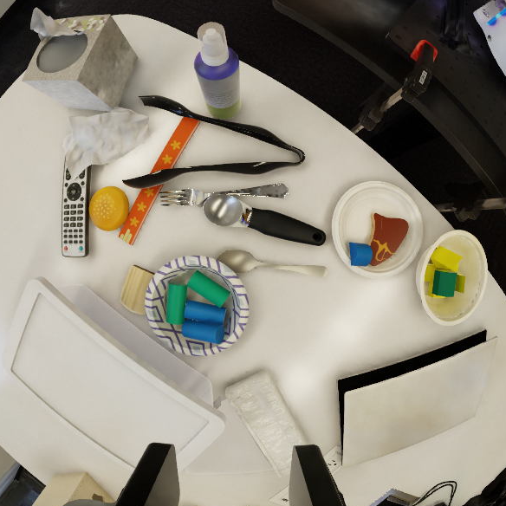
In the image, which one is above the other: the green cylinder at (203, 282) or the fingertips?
The green cylinder at (203, 282)
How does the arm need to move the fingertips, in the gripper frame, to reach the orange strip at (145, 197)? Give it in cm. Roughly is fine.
left 15; up 19; forward 34
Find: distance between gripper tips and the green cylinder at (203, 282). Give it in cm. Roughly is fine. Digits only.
34
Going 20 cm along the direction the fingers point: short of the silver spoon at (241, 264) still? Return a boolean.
True
